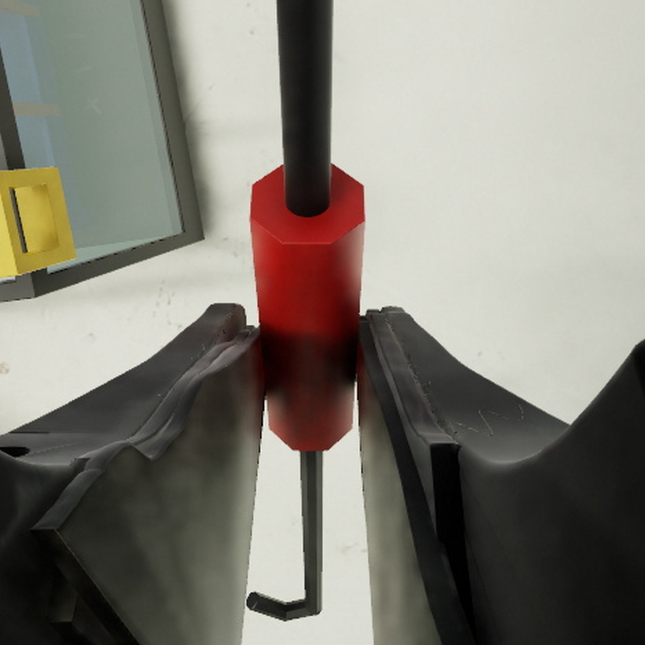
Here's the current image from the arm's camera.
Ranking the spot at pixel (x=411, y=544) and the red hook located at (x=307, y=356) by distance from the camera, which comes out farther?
the red hook located at (x=307, y=356)
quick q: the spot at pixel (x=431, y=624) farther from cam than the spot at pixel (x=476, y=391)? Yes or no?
no
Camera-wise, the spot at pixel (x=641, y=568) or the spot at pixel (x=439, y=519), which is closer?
the spot at pixel (x=641, y=568)
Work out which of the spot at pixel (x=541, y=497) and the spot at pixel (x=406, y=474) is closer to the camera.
the spot at pixel (x=541, y=497)
